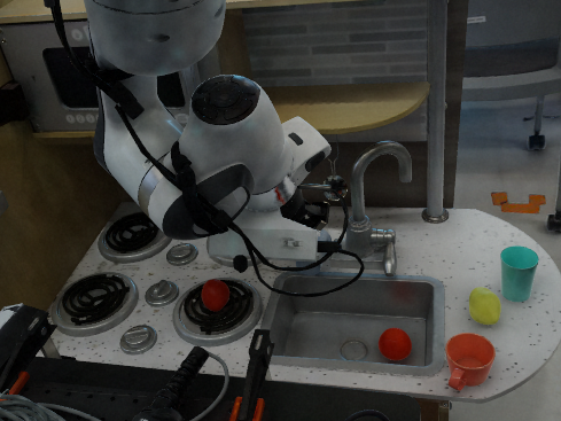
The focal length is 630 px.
The teal cup seen at (517, 278) and the hob knob seen at (164, 287): which of them is farther from the lens? The hob knob is the farther one.
Along the viewing direction, how far away is the yellow lemon seen at (491, 308), in centimetres? About 82.8 centimetres.
what depth is the faucet seen at (357, 199) at
Report lengths in centimetres. Approximately 91.7 centimetres.
From the camera, how far is the stove knob seen at (138, 340), in centimetres? The depth is 89.5 centimetres.
am i right that point (192, 287) is further from camera than the red cup seen at (475, 360) yes
Can you tell how far the grey cable seen at (16, 413) is from the camera, in centimetres? Close to 60.1 centimetres.
Which is the closer of the two, point (358, 258) or point (203, 309)? That would be point (358, 258).
